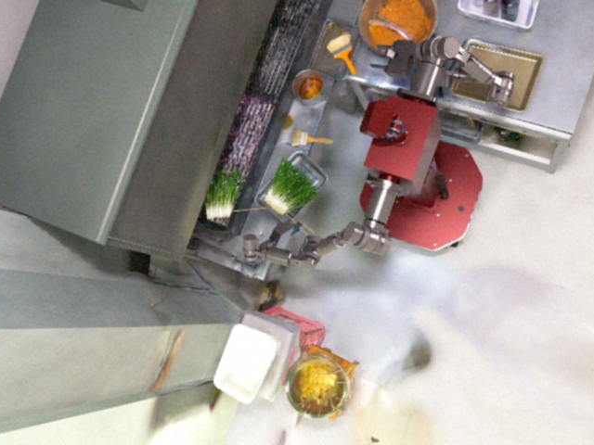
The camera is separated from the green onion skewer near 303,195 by 2.84 m.
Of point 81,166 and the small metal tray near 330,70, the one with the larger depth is the small metal tray near 330,70.
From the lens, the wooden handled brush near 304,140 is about 2.91 m away.
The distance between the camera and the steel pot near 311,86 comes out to 2.92 m.
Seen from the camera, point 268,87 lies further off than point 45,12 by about 0.72 m.
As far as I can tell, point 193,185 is 2.31 m from the camera.
